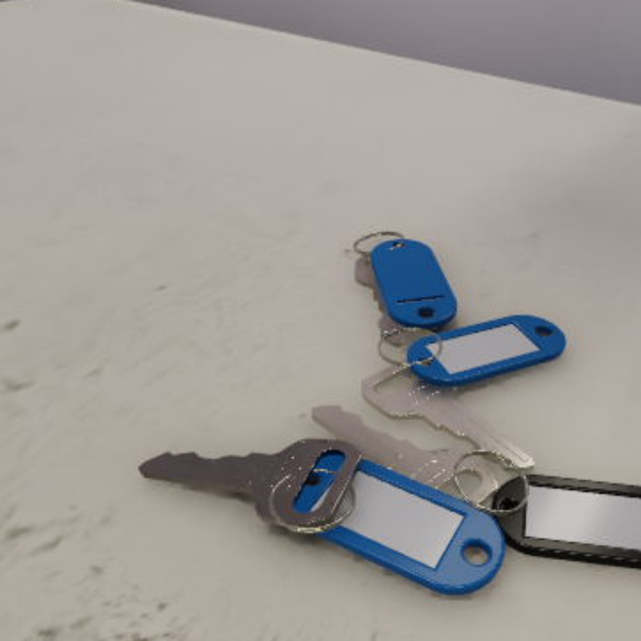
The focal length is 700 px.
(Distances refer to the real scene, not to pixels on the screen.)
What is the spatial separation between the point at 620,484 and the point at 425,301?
0.085 metres

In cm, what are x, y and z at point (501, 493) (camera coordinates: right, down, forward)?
(4.0, 3.9, 15.1)

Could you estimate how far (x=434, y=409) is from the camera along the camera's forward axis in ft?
0.580

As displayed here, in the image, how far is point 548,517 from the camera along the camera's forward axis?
5.71 inches

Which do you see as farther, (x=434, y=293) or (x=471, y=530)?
(x=434, y=293)

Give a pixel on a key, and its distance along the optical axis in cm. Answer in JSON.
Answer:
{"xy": [432, 519], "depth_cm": 14.5}

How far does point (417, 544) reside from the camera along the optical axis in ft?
0.462

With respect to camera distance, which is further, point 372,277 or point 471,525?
point 372,277

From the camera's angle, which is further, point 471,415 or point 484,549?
point 471,415

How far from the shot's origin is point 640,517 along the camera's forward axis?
0.142 metres

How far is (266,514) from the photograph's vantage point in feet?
0.485

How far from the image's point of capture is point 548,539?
5.50 inches

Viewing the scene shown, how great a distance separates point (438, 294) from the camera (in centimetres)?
21.6

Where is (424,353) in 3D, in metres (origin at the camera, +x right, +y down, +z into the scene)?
(0.028, 0.009, 0.191)

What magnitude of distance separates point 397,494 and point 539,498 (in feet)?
0.105

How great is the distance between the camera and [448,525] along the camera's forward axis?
0.144 metres

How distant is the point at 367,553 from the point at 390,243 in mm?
128
